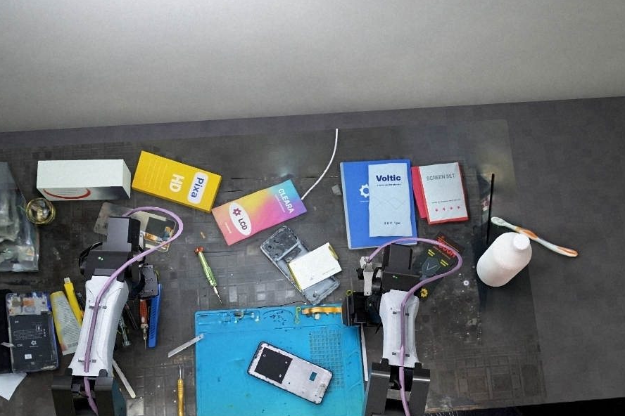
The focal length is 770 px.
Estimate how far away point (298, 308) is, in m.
1.595
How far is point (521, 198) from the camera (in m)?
1.673
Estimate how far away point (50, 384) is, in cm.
154.6
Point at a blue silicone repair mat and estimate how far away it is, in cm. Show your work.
Location: (237, 389)
Edge pixels: (196, 370), (361, 361)
Size in pixels = √((361 − 196)² + (370 − 361)²) = 165 px
Actual size ≈ 33.8 cm
Distance from the camera = focal length × actual size ÷ size in pixels = 770 × 33.8 ÷ 165 = 157.7 cm
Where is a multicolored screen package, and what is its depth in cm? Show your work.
Location: (257, 207)
Edge pixels: (219, 227), (298, 193)
Size in pixels = √((298 − 219)² + (227 − 193)²) = 86 px
Actual size ≈ 18.4 cm
Distance from the camera = focal length × actual size ÷ size in pixels = 770 × 18.4 ÷ 86 = 164.7 cm
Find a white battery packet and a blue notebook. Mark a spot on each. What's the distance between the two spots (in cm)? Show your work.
White battery packet: pixel (393, 178), depth ≈ 165.4 cm
Blue notebook: pixel (355, 213), depth ≈ 164.1 cm
Gap across the image ≈ 11.2 cm
Depth gap = 165.4 − 164.1 = 1.3 cm
Straight-line distance = √(gap across the image² + depth gap²) = √(11.2² + 1.3²) = 11.3 cm
